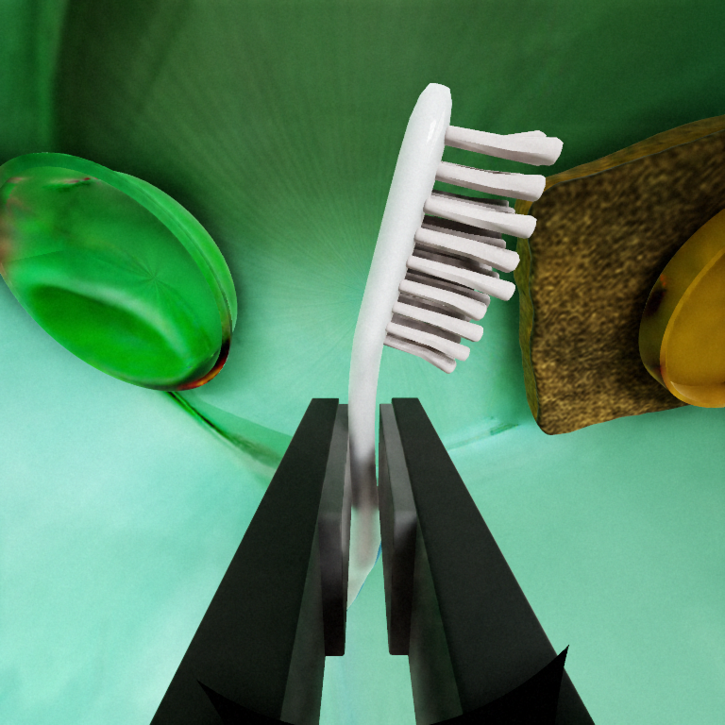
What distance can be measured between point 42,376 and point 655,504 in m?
0.304

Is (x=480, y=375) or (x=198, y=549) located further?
(x=198, y=549)

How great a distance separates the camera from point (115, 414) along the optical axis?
17.7cm

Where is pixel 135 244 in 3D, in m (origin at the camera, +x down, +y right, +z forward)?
(-0.053, -0.102, 0.136)

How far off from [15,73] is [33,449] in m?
0.154

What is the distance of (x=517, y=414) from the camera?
182mm

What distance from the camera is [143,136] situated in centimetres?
12.0

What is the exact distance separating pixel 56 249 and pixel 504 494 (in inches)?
10.72

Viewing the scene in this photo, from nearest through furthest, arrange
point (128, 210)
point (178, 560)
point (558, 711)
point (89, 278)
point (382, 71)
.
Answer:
point (558, 711)
point (382, 71)
point (128, 210)
point (89, 278)
point (178, 560)

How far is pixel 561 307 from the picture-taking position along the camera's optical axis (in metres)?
0.112

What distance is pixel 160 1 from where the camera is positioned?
98mm

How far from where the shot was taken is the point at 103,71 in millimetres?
109

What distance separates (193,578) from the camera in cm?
18.4

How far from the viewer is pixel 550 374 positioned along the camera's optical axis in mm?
127

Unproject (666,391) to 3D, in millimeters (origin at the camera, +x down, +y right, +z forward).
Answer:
(12, 127, 127)

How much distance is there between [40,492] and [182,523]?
7.2 cm

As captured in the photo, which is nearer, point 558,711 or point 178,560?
point 558,711
